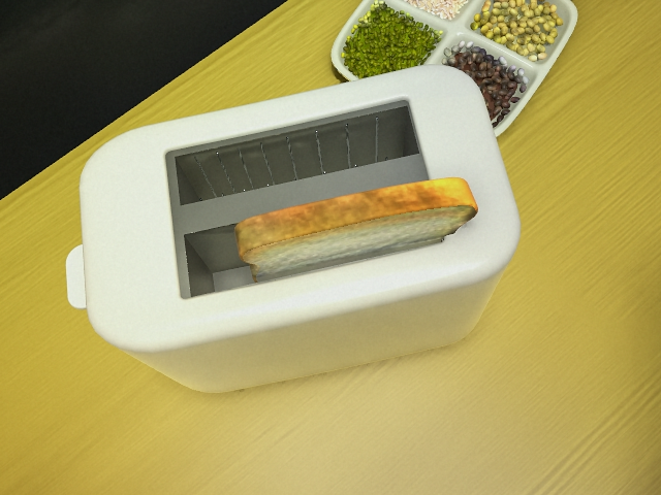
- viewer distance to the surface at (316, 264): 32.4 cm.
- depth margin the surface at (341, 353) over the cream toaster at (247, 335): 8.3 cm.
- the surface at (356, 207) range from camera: 29.4 cm.
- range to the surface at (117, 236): 33.1 cm.
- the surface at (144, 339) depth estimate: 31.3 cm.
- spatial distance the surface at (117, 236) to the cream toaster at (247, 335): 8.4 cm.
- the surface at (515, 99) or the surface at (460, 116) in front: The surface at (460, 116).
